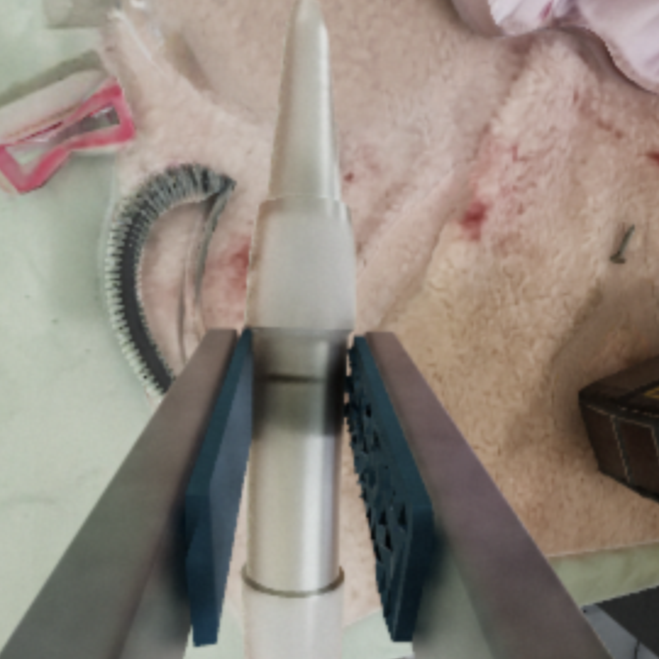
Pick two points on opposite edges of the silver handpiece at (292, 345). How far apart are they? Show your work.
Actual size ~ 1.8 cm
Edge pixels: (254, 345), (348, 347)
Size in the image = sqrt((348 - 254)**2 + (347 - 345)**2) = 94 px
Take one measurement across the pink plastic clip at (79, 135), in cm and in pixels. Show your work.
Actual size ~ 7.0 cm
Edge pixels: (7, 180), (129, 106)
Size in the image = sqrt((129 - 7)**2 + (180 - 106)**2) = 143 px
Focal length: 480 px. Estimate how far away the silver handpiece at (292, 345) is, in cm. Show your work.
Distance from the camera = focal length * actual size / size in the image = 480 * 1.8 / 94 = 9.2 cm
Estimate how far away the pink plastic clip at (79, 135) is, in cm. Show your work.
Distance from the camera = focal length * actual size / size in the image = 480 * 7.0 / 143 = 23.5 cm
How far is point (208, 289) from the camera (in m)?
0.25
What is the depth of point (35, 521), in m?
0.26
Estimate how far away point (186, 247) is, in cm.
24.4
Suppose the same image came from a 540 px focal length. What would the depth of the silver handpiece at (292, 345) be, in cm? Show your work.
Distance from the camera = focal length * actual size / size in the image = 540 * 1.8 / 94 = 10.3 cm
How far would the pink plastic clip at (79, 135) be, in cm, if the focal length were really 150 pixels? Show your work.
Distance from the camera = focal length * actual size / size in the image = 150 * 7.0 / 143 = 7.3 cm
